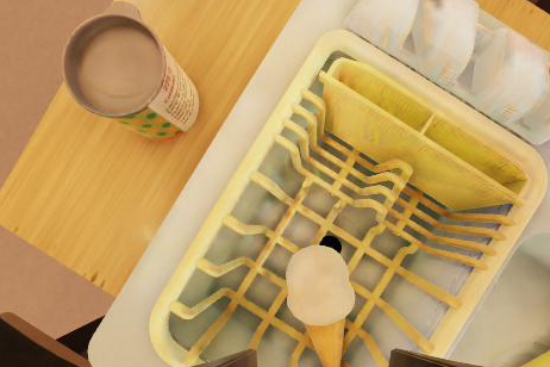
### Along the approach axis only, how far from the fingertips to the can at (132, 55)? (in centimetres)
Roughly 11.5 cm

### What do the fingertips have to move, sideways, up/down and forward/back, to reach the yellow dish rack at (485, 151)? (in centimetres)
8.2 cm right, then 7.7 cm up, then 5.3 cm forward

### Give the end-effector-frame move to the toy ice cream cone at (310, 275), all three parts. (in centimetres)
0.5 cm left, then 1.3 cm up, then 4.0 cm forward

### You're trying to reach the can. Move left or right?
Left

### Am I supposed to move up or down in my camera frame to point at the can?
Up

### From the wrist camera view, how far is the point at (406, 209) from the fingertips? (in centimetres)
Roughly 10.4 cm

